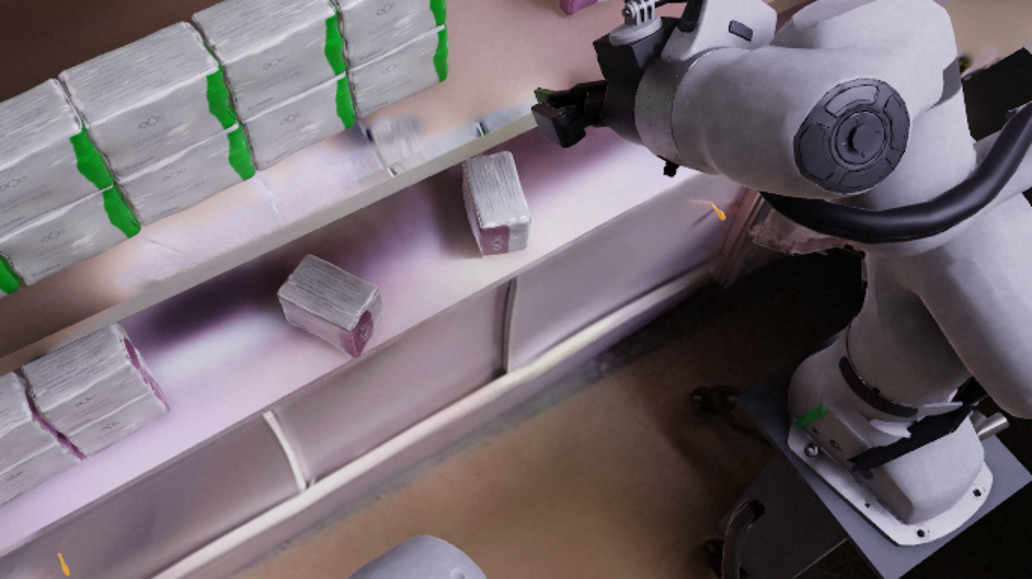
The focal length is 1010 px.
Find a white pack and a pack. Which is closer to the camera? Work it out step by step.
White pack: at (287, 27), depth ≈ 77.3 cm
Pack: at (320, 285), depth ≈ 112.2 cm
Depths: 77.3 < 112.2
Closer to the camera: white pack
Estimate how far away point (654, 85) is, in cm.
70.3
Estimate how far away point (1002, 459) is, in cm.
108.4
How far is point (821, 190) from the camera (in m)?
0.593
